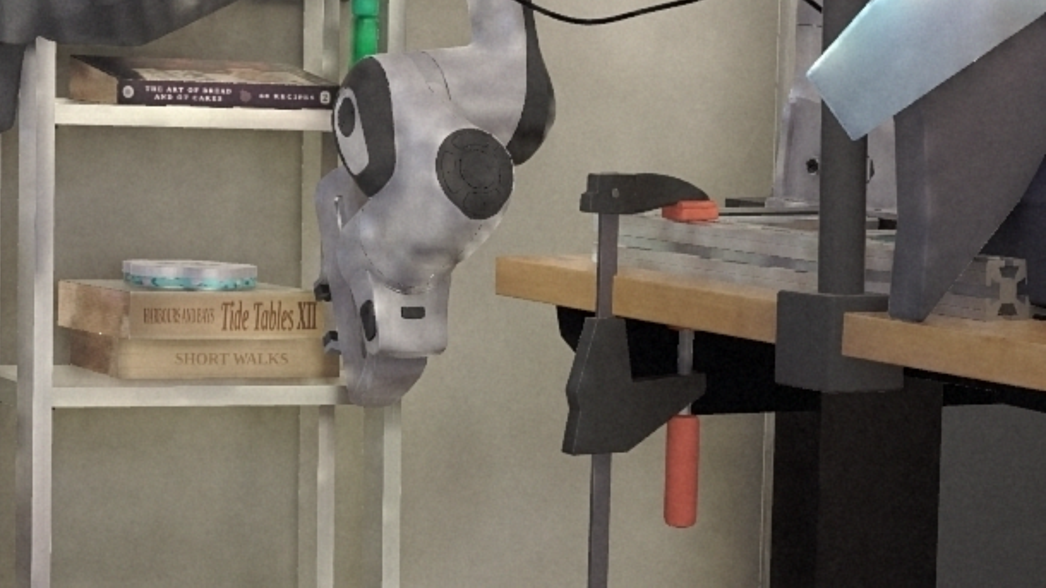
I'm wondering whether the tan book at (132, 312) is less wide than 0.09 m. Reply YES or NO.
YES

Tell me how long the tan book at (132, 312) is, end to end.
Approximately 0.23 m

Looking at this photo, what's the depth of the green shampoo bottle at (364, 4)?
Approximately 3.01 m

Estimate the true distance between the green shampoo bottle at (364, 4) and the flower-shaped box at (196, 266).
Approximately 0.27 m

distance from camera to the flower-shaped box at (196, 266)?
Approximately 3.04 m

